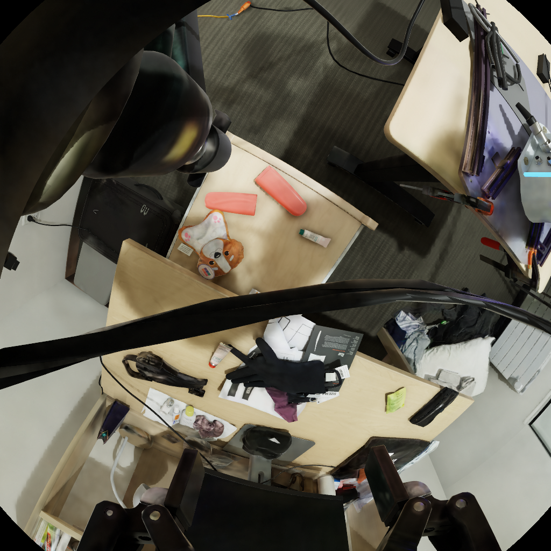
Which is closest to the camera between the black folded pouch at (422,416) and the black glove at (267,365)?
The nearer one is the black glove.
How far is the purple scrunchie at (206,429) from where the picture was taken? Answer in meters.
I'd estimate 0.607 m.
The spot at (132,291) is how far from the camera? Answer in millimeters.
That's 485 mm.
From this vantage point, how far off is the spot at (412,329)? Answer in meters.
It's roughly 1.287 m from the lens.
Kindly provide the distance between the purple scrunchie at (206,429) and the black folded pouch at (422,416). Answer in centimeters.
Estimated: 67.2 cm.
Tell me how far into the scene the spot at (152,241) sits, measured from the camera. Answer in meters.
About 0.998 m from the camera.
